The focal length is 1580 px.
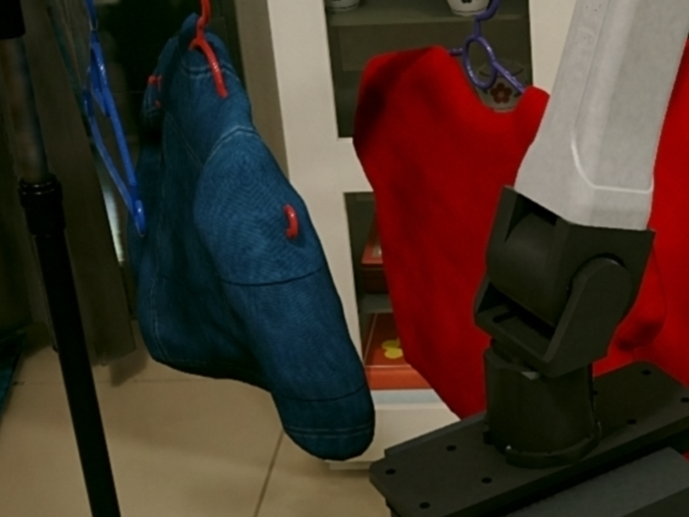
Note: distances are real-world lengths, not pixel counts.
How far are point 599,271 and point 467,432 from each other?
0.482ft

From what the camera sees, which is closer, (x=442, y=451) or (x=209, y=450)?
(x=442, y=451)

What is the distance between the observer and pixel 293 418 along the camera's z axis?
3.925 ft

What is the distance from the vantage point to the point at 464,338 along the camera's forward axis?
4.345 ft

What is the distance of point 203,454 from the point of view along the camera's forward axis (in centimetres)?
235.7

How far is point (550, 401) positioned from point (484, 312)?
0.223 feet

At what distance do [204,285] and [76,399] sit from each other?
0.583ft

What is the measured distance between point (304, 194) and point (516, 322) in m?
1.168

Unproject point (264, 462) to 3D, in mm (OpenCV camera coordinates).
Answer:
(-114, 294, 2319)

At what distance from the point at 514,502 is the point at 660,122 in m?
0.229

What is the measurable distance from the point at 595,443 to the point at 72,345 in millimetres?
614

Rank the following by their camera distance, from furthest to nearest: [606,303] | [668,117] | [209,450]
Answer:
[209,450] → [668,117] → [606,303]

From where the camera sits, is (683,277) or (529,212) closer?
(529,212)

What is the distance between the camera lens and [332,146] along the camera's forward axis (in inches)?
79.72

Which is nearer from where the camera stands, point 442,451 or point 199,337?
point 442,451

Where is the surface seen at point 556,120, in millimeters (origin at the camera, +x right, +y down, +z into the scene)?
(115, -75, 853)

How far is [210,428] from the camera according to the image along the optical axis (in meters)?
2.417

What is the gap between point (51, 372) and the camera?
8.597 ft

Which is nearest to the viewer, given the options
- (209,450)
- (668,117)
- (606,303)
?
(606,303)

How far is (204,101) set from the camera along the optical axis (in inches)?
49.20

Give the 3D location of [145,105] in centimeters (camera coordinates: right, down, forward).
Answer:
(-17.7, -13.7, 144.2)

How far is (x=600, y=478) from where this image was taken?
2.999 feet

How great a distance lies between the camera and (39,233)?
134.1 cm
